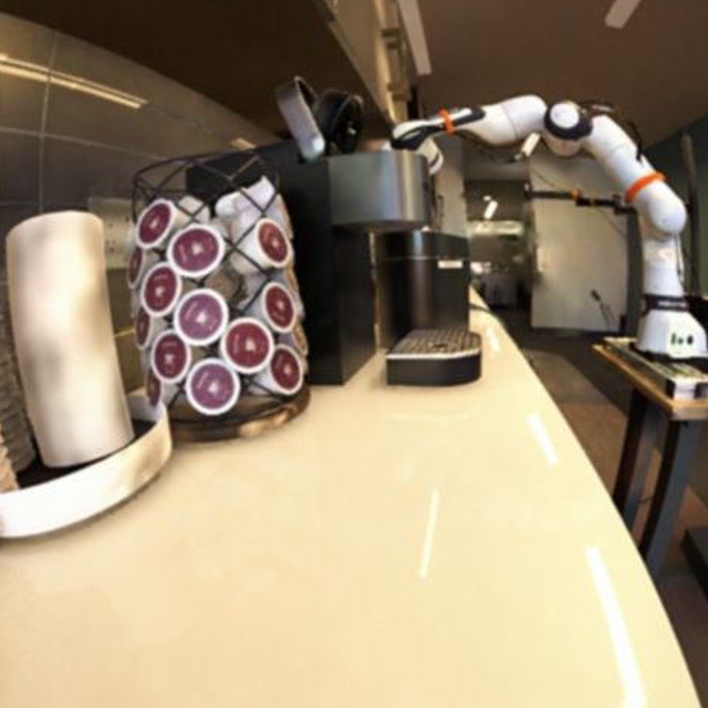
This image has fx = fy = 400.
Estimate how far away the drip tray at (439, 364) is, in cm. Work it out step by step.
Actual size ≈ 12.3 cm
Opposite edges: (385, 357), (481, 357)
Apparent size = 481 − 385 = 96 px
Depth = focal length × actual size / apparent size = 400 × 12.3 / 96 = 51.2 cm
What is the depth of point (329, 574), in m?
0.19
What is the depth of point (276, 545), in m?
0.22
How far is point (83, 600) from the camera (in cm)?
15.9
